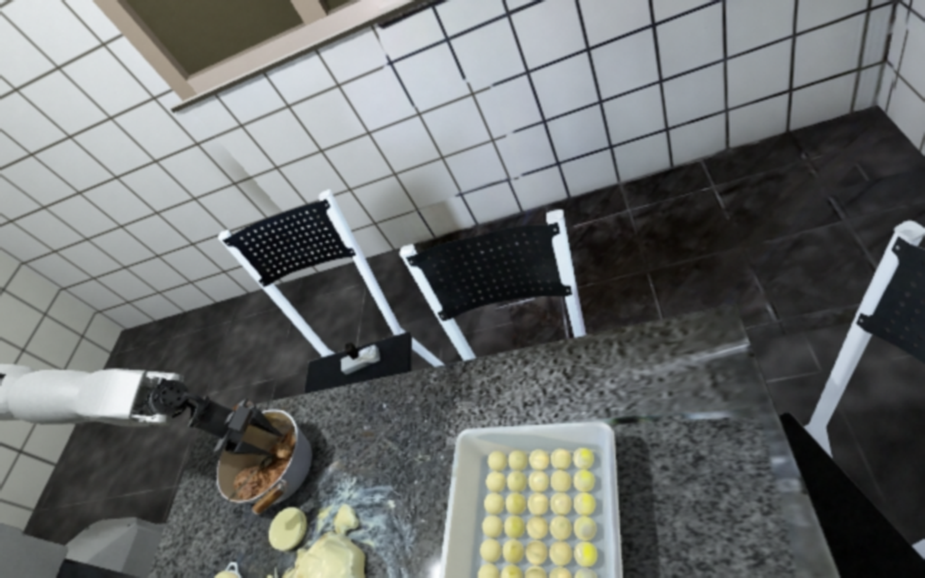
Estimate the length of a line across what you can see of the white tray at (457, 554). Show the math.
True size ≈ 26.8 cm
Edges: (448, 499), (618, 499)
Size in pixels = 618 - 448 = 170 px
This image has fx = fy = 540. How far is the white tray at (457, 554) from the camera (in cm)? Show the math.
Distance = focal length * true size / size in pixels = 540 * 26.8 / 170 = 85.1 cm
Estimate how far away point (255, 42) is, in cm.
181.4
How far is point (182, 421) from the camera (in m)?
2.391
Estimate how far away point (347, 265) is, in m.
2.611
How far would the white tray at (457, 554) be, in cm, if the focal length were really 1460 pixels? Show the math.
Distance = focal length * true size / size in pixels = 1460 * 26.8 / 170 = 230.2 cm
